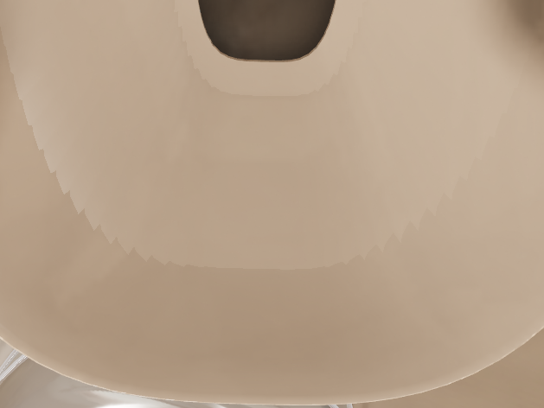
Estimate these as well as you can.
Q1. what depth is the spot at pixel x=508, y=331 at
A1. 92 millimeters

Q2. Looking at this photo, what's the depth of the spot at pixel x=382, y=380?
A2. 95 millimeters

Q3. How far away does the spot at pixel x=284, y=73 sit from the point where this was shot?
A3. 92 millimeters

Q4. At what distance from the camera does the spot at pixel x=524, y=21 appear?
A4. 82 millimeters

